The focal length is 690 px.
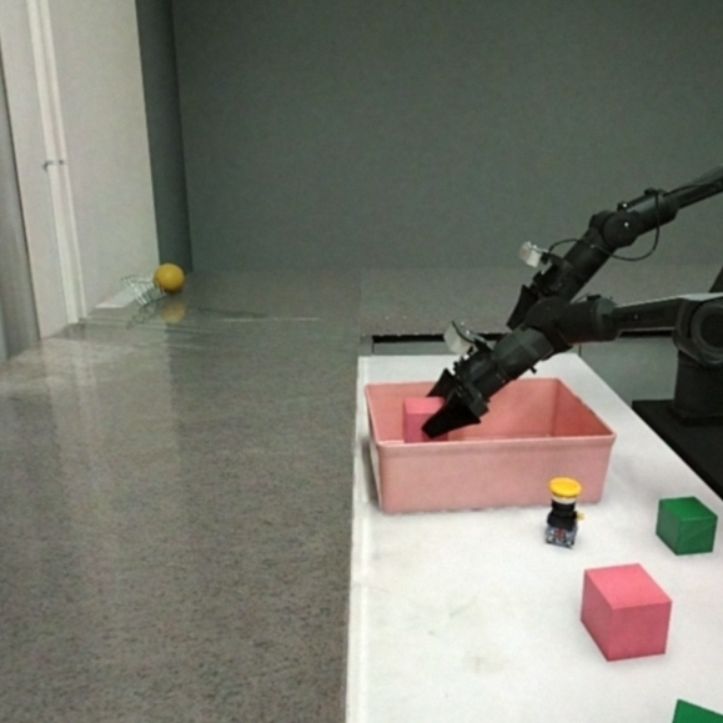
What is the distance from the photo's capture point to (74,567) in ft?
2.106

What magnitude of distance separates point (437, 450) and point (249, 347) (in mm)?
550

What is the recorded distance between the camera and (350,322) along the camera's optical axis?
1459mm

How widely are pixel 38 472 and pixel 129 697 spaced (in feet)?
1.348

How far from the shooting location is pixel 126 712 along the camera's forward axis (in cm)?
48.0

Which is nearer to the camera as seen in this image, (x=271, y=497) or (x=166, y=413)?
(x=271, y=497)

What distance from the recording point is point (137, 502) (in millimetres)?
751

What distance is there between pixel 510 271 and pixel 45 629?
1657 millimetres

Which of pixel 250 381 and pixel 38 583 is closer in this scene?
pixel 38 583

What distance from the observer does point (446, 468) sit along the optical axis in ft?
2.867

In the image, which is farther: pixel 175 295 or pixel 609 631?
pixel 175 295

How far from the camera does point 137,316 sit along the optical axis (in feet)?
5.079

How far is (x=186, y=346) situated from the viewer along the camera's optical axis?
1.313 meters

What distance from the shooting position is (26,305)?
1345 mm

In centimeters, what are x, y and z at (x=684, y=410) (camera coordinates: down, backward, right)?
(8.4, -115.4, 55.5)

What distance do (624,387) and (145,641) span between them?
1.298 meters

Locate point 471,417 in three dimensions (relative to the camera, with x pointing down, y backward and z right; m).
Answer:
(0.075, -0.918, 0.148)
